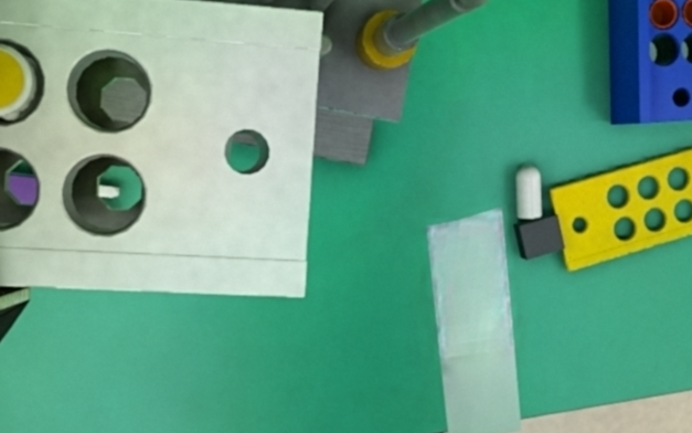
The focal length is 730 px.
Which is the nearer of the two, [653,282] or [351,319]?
[351,319]

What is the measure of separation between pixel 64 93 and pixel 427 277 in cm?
33.1

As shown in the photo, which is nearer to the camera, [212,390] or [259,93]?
[259,93]

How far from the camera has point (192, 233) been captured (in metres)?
0.149

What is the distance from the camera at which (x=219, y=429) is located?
0.435 meters

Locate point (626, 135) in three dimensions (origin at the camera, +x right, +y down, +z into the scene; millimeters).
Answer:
(175, -51, 465)

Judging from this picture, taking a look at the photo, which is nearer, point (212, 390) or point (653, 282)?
point (212, 390)

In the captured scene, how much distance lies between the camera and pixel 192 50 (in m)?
0.146

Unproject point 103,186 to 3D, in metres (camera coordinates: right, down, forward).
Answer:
(-0.136, -0.017, 0.400)

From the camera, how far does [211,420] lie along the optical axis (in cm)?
43.4

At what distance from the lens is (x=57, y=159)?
0.469 ft

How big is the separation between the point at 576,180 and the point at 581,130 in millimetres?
31

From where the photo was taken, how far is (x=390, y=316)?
44.8cm

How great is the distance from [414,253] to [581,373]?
0.447 feet

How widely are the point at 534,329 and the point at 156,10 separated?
0.376 meters

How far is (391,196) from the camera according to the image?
44.0cm

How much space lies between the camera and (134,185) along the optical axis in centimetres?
41.2
